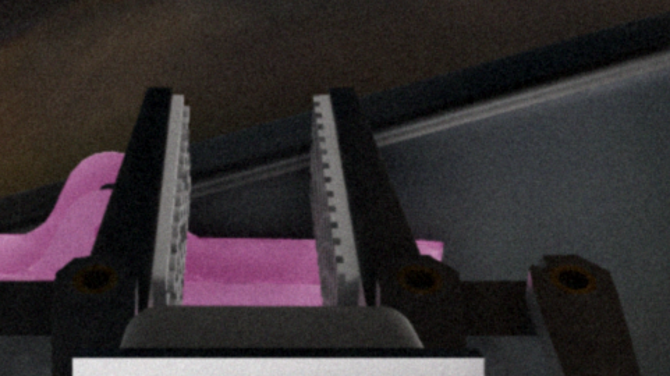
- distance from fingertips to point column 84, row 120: 16.1 cm.
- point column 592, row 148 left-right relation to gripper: Right.
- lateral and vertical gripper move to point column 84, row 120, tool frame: 5.4 cm left / 7.2 cm down.
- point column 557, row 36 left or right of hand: Right.
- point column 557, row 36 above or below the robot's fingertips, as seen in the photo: Above.
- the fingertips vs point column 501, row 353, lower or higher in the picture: Higher.
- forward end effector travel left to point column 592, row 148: 0.7 cm.
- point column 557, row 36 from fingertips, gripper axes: 8.4 cm right / 1.6 cm down / 8.3 cm forward.
